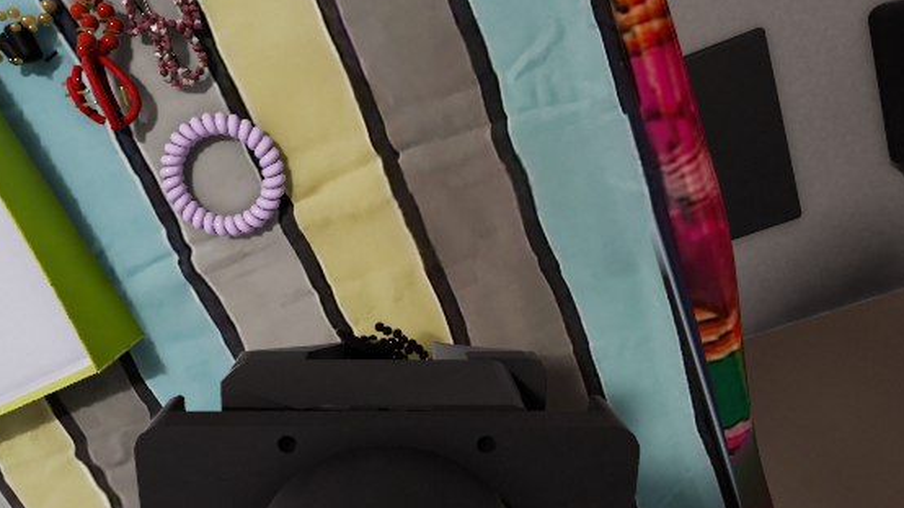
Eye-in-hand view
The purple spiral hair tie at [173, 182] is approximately 0.053 m in width.
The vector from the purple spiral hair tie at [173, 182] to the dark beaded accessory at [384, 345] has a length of 0.117 m.
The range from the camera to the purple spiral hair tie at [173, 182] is 0.226 m.
